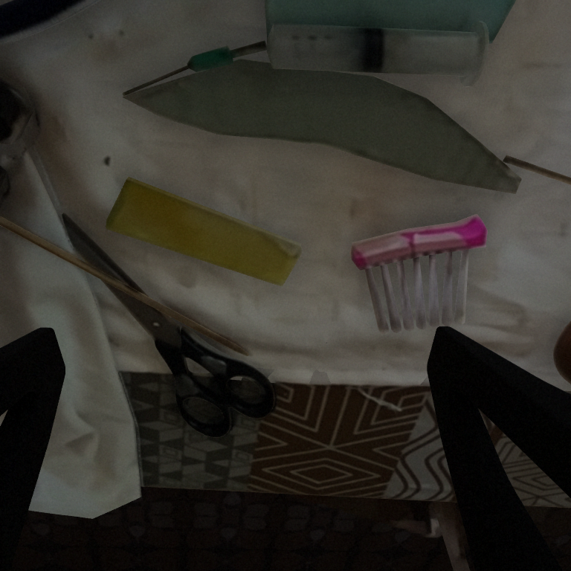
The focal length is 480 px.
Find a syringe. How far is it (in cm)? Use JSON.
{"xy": [433, 61], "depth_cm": 18.7}
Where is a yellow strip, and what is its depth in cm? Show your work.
Position in the image: (229, 242)
Edge pixels: (115, 201), (292, 269)
Span in pixels = sqrt((292 - 115)^2 + (269 - 201)^2) = 190 px
Physical span: about 9.4 cm
Distance from the camera = focal length * physical span / span in pixels = 480 * 9.4 / 190 = 23.7 cm
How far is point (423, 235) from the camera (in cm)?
24.2
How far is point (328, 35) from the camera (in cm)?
18.2
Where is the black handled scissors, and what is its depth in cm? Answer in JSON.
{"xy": [158, 324], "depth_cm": 27.4}
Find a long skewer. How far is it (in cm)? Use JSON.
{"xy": [84, 265], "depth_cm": 23.9}
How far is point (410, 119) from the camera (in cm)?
21.5
